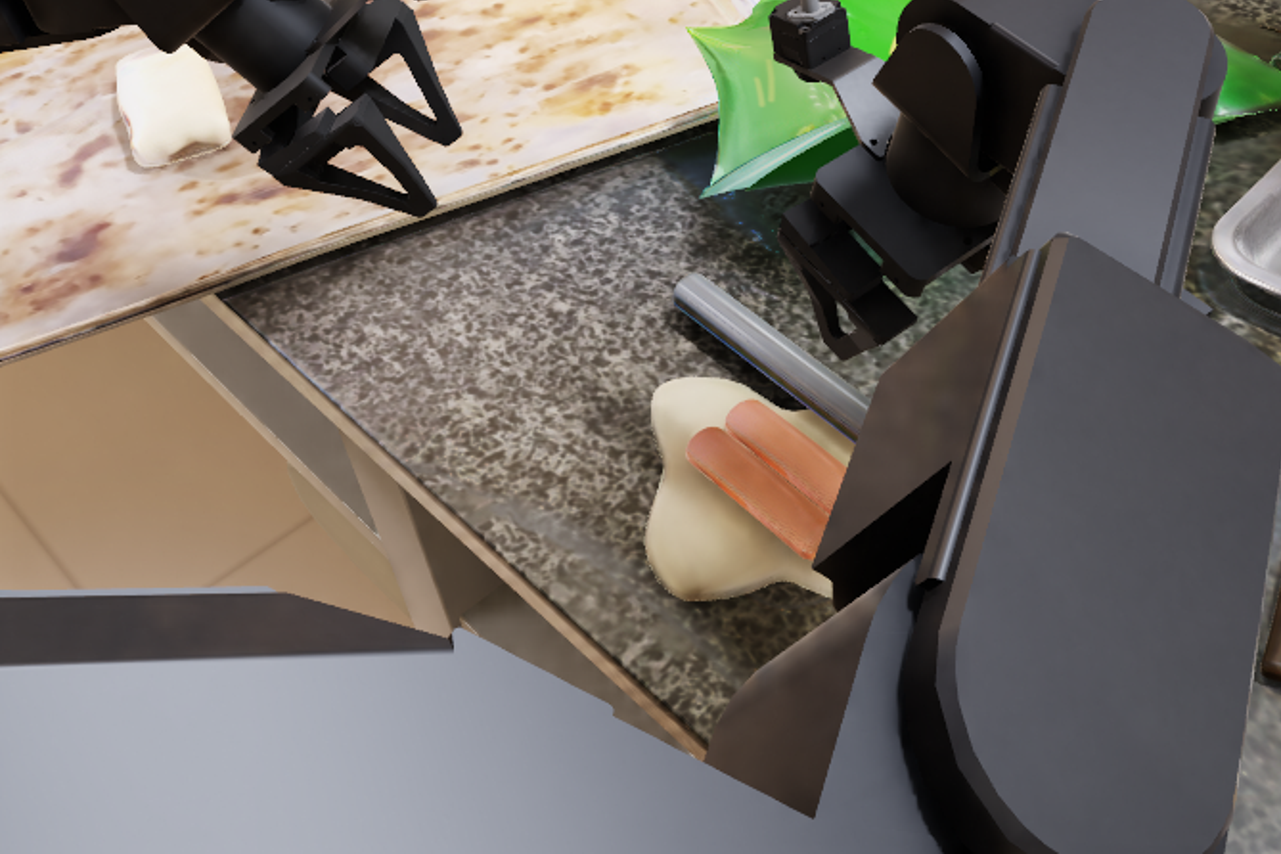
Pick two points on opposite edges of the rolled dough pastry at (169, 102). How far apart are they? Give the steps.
Actual span ≈ 6.6 cm
Opposite edges: (122, 117), (218, 88)
Apparent span = √((218 − 122)² + (117 − 88)²) = 100 px
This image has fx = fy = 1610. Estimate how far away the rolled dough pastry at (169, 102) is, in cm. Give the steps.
Depth = focal length × actual span ÷ apparent span = 1610 × 6.6 ÷ 100 = 106.3 cm
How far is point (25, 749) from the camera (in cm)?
27.4
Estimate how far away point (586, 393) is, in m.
0.90
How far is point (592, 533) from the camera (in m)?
0.82
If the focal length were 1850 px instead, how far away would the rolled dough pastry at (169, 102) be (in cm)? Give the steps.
Depth = focal length × actual span ÷ apparent span = 1850 × 6.6 ÷ 100 = 122.1 cm
